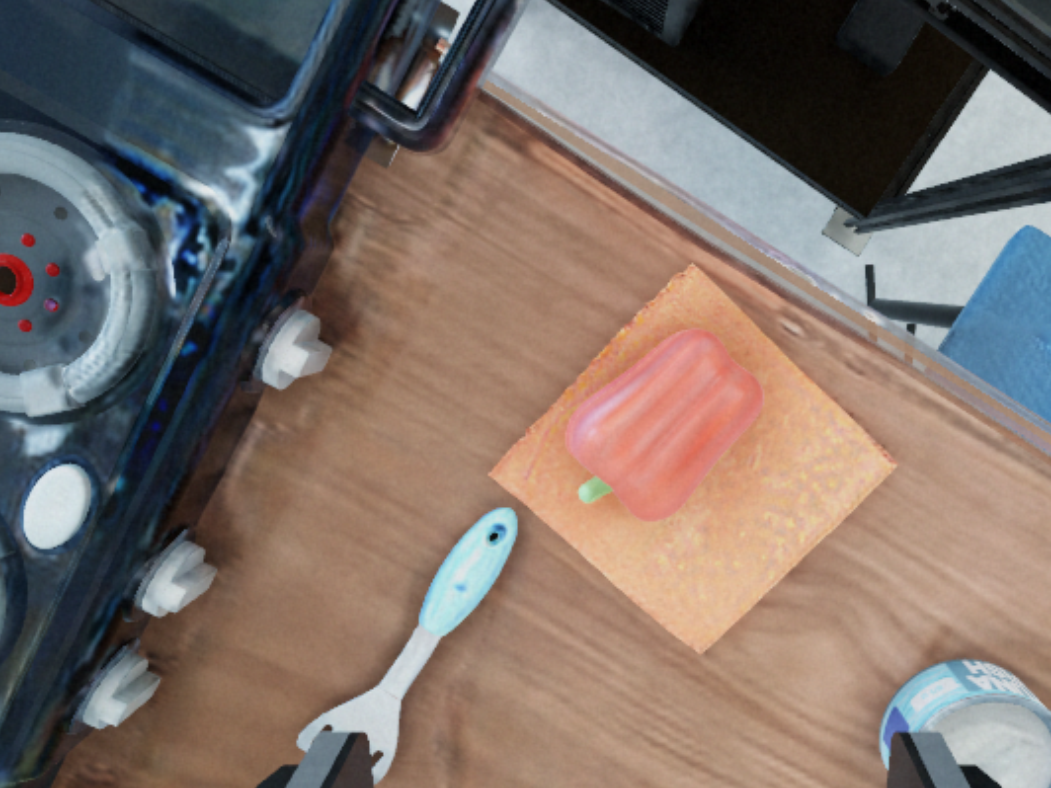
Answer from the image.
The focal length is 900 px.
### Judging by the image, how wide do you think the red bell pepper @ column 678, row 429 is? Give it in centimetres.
The real width of the red bell pepper @ column 678, row 429 is roughly 4.4 cm.

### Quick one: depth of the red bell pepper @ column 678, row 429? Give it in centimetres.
The red bell pepper @ column 678, row 429 is at a depth of 28.9 cm.

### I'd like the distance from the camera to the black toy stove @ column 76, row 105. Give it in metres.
From the lens, the black toy stove @ column 76, row 105 is about 0.265 m away.

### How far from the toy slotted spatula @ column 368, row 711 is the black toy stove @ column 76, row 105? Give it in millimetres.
From the black toy stove @ column 76, row 105 to the toy slotted spatula @ column 368, row 711 it is 222 mm.

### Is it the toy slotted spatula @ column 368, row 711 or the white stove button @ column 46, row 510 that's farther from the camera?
Out of the toy slotted spatula @ column 368, row 711 and the white stove button @ column 46, row 510, the one further from the camera is the toy slotted spatula.

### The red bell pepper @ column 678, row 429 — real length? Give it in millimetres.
Measured end to end, the red bell pepper @ column 678, row 429 is approximately 68 mm.

